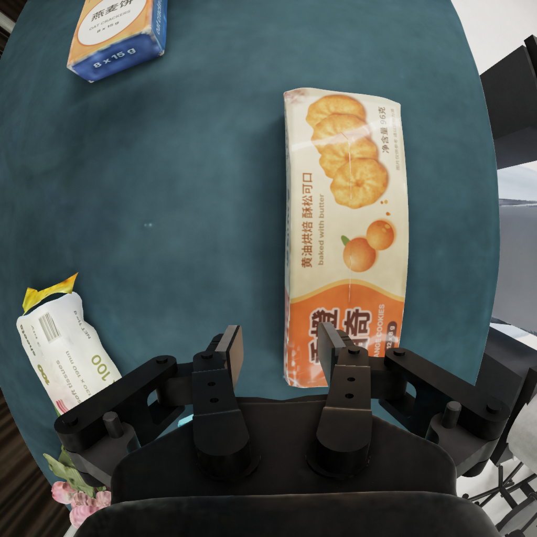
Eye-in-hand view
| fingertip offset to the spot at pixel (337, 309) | right by 4.1cm, up by 0.7cm, forward by 4.2cm |
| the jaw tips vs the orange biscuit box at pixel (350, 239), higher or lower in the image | lower |
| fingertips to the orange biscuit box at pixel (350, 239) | right by 4.8cm, up by 5.6cm, forward by 4.3cm |
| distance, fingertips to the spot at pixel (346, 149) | 13.5cm |
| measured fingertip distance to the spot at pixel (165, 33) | 31.6cm |
